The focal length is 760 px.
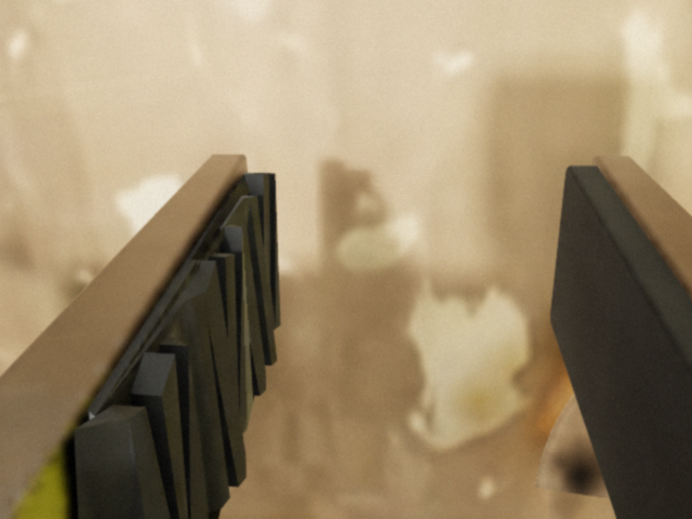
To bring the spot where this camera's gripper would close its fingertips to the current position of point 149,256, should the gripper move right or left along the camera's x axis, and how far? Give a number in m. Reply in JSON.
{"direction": "left", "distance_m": 0.023}

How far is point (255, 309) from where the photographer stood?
0.074m

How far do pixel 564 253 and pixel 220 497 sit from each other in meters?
0.043

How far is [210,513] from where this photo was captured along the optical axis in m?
0.061

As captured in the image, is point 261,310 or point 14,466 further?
point 261,310

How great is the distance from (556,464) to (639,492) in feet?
0.216

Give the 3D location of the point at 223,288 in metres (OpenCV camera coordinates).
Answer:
(-0.010, 0.002, 0.061)

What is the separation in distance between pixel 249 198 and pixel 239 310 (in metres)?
0.011

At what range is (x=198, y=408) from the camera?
0.056m

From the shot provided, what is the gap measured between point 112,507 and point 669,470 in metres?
0.034

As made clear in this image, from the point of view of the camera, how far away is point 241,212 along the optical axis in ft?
0.226

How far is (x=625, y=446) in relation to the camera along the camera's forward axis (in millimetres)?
57

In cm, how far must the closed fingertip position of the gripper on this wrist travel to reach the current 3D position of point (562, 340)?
1.9

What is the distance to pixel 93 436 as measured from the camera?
4.0 cm

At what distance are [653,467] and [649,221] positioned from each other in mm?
22

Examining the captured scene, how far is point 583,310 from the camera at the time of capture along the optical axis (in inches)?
2.79

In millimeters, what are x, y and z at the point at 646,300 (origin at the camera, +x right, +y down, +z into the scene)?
(21, 3, 53)

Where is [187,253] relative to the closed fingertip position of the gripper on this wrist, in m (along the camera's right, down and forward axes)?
(-0.021, 0.001, -0.024)

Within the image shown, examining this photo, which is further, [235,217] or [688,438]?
[235,217]

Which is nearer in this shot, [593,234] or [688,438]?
[688,438]

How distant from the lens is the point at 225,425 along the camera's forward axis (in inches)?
2.41

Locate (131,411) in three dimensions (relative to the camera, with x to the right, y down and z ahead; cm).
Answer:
(-1.2, 0.8, 4.2)

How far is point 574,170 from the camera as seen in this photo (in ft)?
0.253
